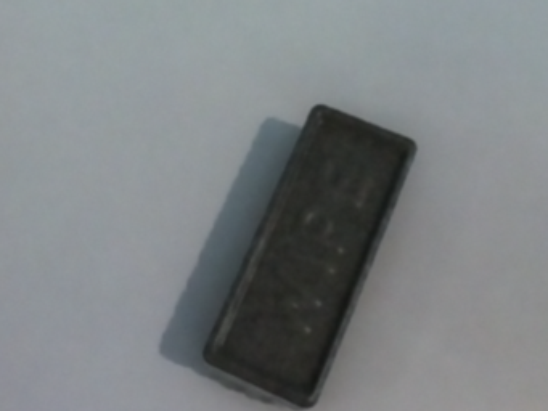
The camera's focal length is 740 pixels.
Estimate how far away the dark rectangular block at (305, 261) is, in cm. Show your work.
True span ≈ 12.7 cm
Opposite edges: (253, 391), (364, 120)
Apparent span = √((364 − 253)² + (391 − 120)²) = 293 px
Distance = focal length × true span ÷ apparent span = 740 × 12.7 ÷ 293 = 32.1 cm
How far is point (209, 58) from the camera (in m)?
0.372
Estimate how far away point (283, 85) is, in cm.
36.6
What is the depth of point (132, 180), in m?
0.353
